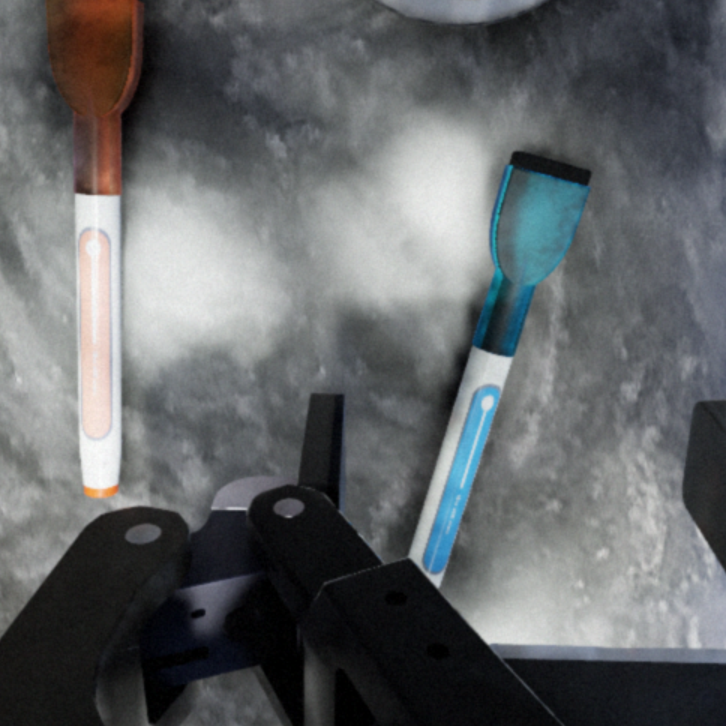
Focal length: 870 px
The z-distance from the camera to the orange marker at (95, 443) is 209 millimeters.
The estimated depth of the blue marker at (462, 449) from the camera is 208 millimeters.
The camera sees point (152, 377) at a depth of 216 millimeters.
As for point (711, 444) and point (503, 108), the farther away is point (503, 108).
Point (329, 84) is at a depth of 201 millimeters.
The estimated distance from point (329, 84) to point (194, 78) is 31 millimeters.
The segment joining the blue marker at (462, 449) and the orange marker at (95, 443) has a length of 88 millimeters.
